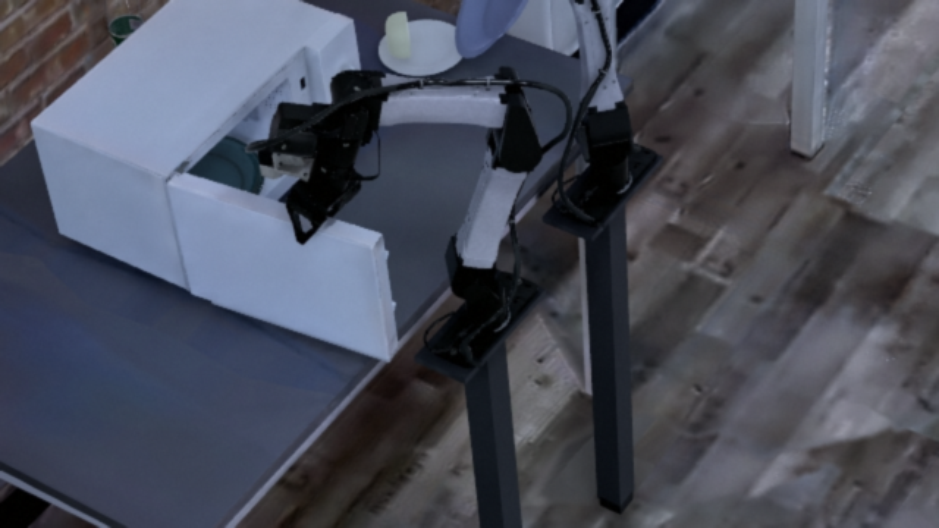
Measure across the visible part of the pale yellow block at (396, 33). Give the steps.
Actual span: about 8.0 cm
Endpoints: (394, 13), (400, 58)
Span in the image = sqrt((400 - 394)^2 + (58 - 13)^2) = 45 px
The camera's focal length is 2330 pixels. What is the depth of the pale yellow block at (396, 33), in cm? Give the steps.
Depth = focal length * actual span / span in the image = 2330 * 8.0 / 45 = 414.2 cm
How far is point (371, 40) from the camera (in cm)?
415.1
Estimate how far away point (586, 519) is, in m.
4.32
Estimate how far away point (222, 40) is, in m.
3.75
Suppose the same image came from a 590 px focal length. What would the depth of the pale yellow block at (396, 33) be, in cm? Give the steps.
Depth = focal length * actual span / span in the image = 590 * 8.0 / 45 = 104.9 cm
